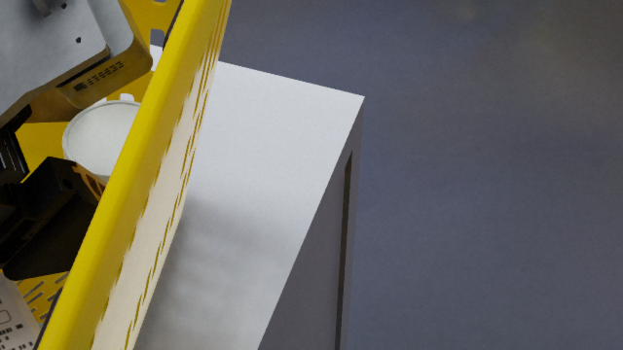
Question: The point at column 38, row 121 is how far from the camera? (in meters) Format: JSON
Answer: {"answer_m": 0.65}

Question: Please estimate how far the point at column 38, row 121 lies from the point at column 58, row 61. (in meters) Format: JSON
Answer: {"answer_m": 0.13}

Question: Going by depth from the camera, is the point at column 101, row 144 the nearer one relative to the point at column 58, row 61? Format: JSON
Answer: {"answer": false}

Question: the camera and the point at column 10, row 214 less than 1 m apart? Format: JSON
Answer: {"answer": true}

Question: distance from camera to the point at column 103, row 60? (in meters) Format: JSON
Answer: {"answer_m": 0.53}

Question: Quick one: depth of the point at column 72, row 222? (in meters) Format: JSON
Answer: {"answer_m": 0.56}

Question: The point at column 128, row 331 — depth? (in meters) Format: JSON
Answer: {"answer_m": 0.59}

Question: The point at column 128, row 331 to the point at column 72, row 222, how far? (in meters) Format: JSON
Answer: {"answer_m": 0.06}

